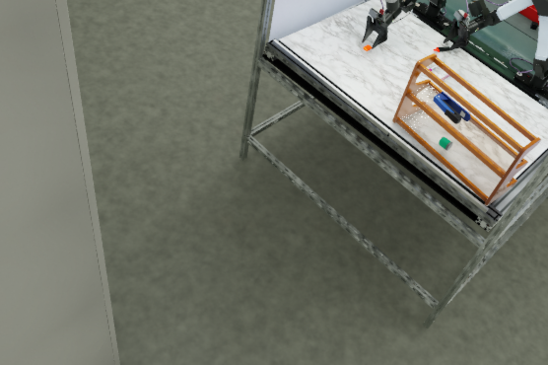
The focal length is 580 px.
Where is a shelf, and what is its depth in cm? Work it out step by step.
Position in the image: (474, 141)
Edges: (406, 86), (516, 174)
Size in the image = sqrt((516 - 406)^2 + (174 - 86)^2) = 141 px
Real size ≈ 50.5 cm
Depth = focal length * real size / size in the image = 580 * 50.5 / 141 = 207.7 cm
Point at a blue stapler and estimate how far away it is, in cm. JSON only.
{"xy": [446, 103], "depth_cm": 211.7}
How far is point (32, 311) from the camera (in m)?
1.405
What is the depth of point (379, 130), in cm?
224.7
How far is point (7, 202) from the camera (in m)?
1.111
